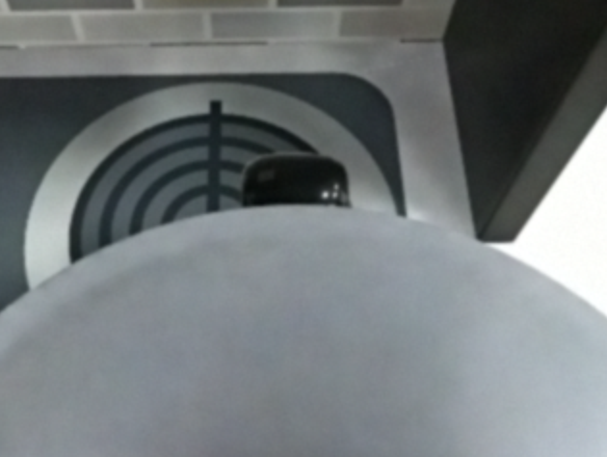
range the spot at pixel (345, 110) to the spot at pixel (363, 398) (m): 0.171
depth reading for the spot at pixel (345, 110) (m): 0.255
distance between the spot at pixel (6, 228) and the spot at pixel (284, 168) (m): 0.130
